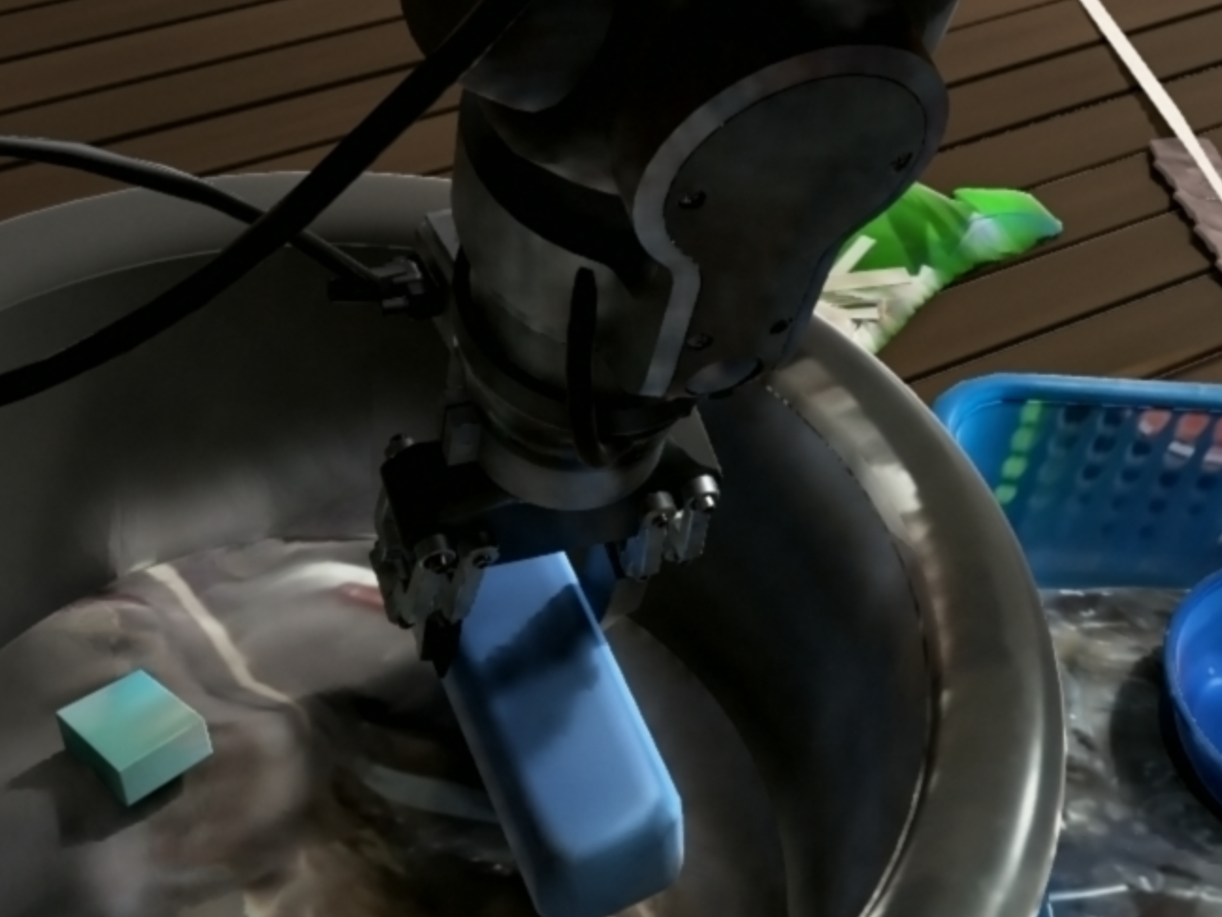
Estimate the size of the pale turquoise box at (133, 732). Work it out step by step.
Physical size ≈ 3.8 cm
Edges: (85, 764), (182, 702)
Size in pixels = sqrt((182 - 85)^2 + (764 - 702)^2) = 115 px
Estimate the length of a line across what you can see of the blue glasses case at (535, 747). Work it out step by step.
Physical size ≈ 5.4 cm
Edges: (480, 771), (636, 706)
Size in pixels = sqrt((636 - 480)^2 + (771 - 706)^2) = 169 px
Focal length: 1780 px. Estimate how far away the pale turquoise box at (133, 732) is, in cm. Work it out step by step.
Depth = focal length * physical size / size in pixels = 1780 * 3.8 / 115 = 58.8 cm
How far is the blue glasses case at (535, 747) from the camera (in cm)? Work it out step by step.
Depth = focal length * physical size / size in pixels = 1780 * 5.4 / 169 = 56.9 cm
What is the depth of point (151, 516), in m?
0.681
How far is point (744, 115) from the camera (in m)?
0.284
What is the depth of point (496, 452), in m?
0.449
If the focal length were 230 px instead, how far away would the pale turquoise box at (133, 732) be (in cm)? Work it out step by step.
Depth = focal length * physical size / size in pixels = 230 * 3.8 / 115 = 7.6 cm
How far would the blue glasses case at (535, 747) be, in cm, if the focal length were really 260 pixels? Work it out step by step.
Depth = focal length * physical size / size in pixels = 260 * 5.4 / 169 = 8.3 cm
